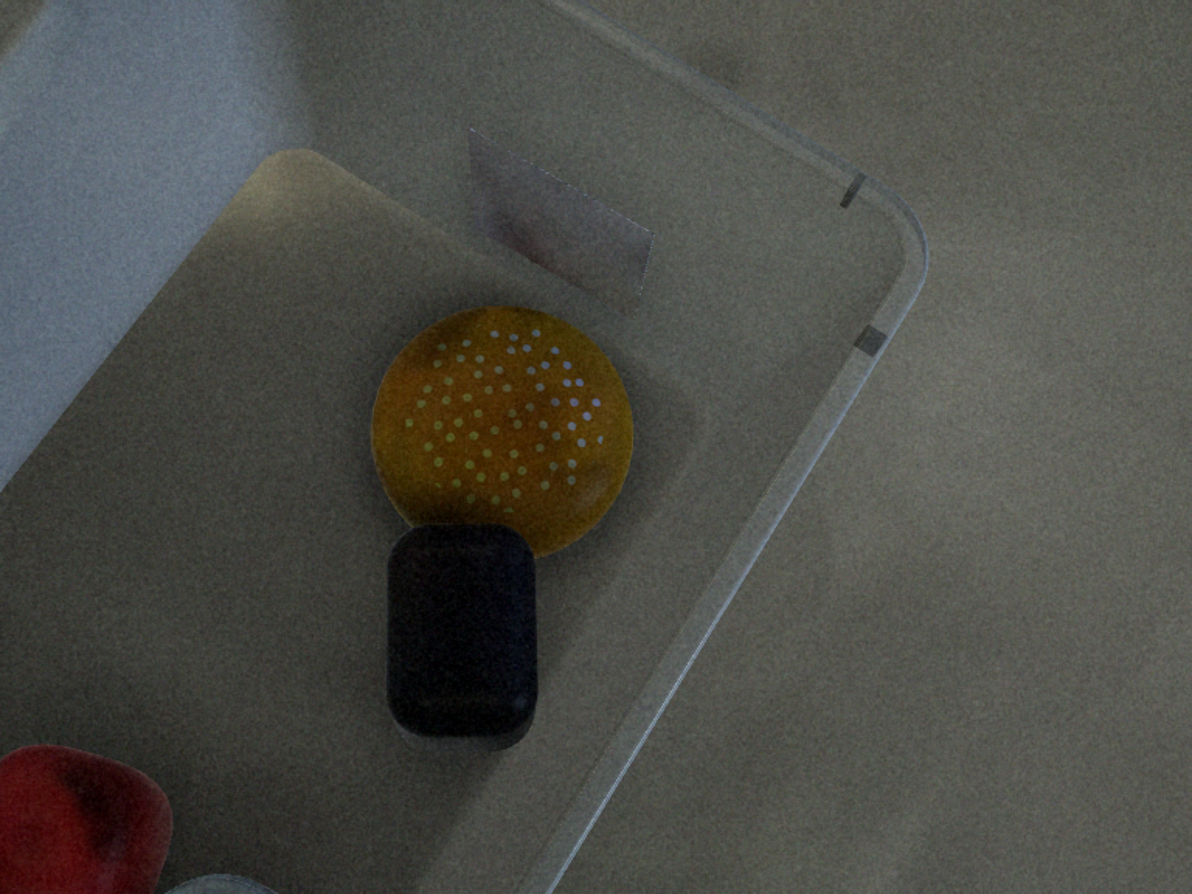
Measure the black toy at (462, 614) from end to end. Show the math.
Actual span: about 5.7 cm
Opposite edges: (462, 523), (462, 752)
Apparent span = 752 - 523 = 229 px
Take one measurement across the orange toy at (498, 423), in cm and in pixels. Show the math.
Actual span: about 6.8 cm
Opposite edges: (377, 393), (629, 457)
Apparent span = sqrt((629 - 377)^2 + (457 - 393)^2) = 260 px
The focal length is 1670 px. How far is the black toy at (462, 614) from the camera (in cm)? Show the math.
Depth = focal length * actual span / apparent span = 1670 * 5.7 / 229 = 41.6 cm
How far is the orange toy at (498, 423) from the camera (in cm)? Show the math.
Depth = focal length * actual span / apparent span = 1670 * 6.8 / 260 = 43.7 cm
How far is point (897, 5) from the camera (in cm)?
51.0
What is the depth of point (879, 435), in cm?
46.9
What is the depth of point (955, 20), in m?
0.511
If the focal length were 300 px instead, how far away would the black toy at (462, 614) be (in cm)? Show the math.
Depth = focal length * actual span / apparent span = 300 * 5.7 / 229 = 7.5 cm
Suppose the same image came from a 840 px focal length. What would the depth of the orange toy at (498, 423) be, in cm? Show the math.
Depth = focal length * actual span / apparent span = 840 * 6.8 / 260 = 22.0 cm
